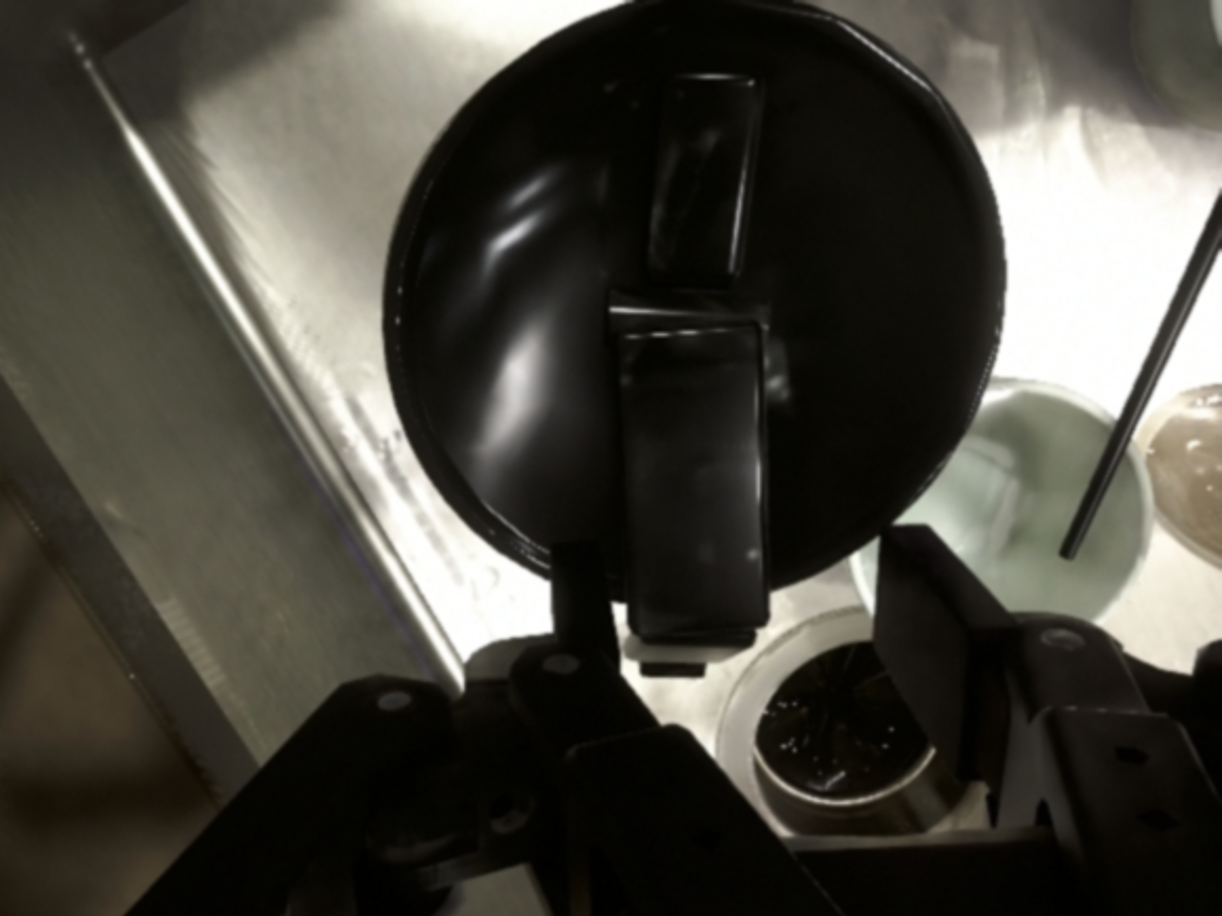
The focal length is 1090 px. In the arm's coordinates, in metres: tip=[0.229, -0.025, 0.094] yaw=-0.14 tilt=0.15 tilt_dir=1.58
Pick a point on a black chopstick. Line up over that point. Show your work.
Black chopstick: at (1125, 423)
Going straight down, the gripper lands at: (725, 573)
Gap right in the image ≈ 0.132 m
Gap up in the image ≈ 0.001 m
Image right, in the arm's axes = (cos(yaw), sin(yaw)) = (cos(-0.14), sin(-0.14)) = (0.990, -0.140)
Image up, in the arm's axes = (-sin(yaw), cos(yaw)) = (0.140, 0.990)
Move = gap right · image right + gap up · image up = 0.132 · (0.990, -0.140) + 0.001 · (0.140, 0.990) = (0.131, -0.017) m
Target = tip + move = (0.229, -0.025) + (0.131, -0.017) = (0.360, -0.042) m
Length of the move = √(0.131² + (-0.017)²) = 0.132 m
Already lined up (within 0.02 m)? 0.132 ≥ 0.02, so no
